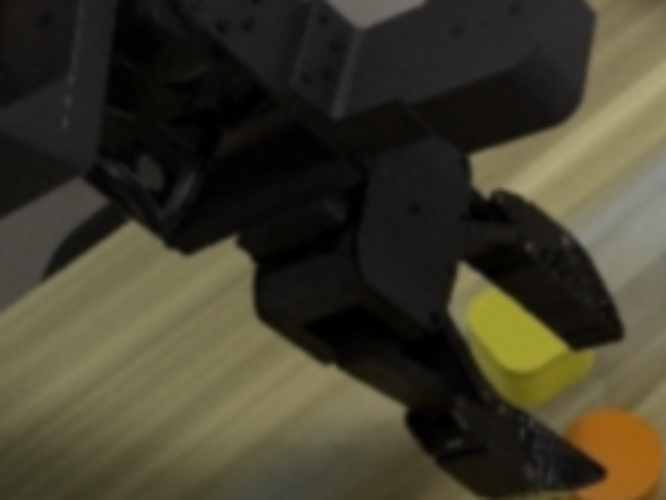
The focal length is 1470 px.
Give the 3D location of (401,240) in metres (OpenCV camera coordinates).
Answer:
(0.024, -0.003, 0.507)

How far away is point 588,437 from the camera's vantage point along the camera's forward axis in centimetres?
70.5

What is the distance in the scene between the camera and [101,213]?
1.518 meters

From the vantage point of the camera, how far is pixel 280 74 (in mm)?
453

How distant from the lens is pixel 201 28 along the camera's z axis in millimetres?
436

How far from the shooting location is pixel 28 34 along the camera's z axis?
1.448 feet

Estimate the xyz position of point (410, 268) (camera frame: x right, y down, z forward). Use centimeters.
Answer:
(2.7, 0.6, 50.7)

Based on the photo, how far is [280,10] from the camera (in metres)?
0.461

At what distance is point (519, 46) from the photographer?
0.415 m

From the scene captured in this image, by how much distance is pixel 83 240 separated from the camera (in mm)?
1499

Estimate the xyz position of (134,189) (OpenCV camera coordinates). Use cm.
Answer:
(-6.1, -1.8, 45.9)

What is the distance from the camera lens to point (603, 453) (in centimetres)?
69.9
